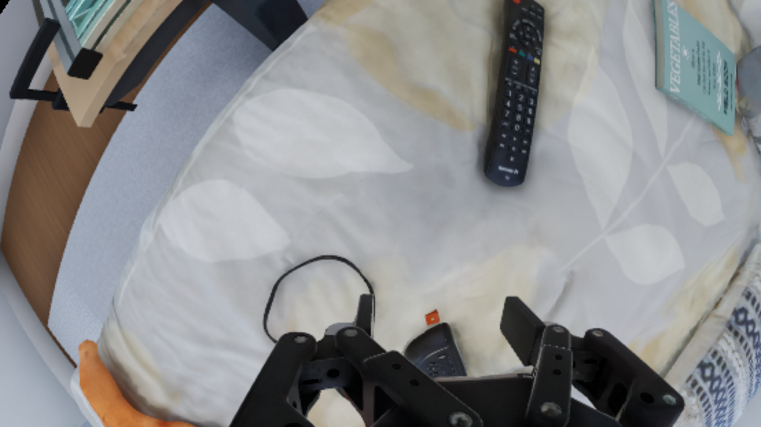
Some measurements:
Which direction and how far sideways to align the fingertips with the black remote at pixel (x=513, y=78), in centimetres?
Right 9.8 centimetres.
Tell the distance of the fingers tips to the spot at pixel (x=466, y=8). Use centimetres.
29.2 centimetres.
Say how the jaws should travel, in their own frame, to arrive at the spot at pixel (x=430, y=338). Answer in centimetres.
Right 2.4 centimetres, down 11.3 centimetres, forward 14.6 centimetres.
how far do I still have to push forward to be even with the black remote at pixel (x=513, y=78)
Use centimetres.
13.8 centimetres.
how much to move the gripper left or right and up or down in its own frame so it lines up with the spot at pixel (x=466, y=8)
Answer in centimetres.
Right 5.5 centimetres, up 24.6 centimetres.
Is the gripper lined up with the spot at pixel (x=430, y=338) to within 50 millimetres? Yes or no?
No.
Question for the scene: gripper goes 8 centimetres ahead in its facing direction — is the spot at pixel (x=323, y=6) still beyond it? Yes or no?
Yes.
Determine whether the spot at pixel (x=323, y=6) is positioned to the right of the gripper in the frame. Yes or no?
No.
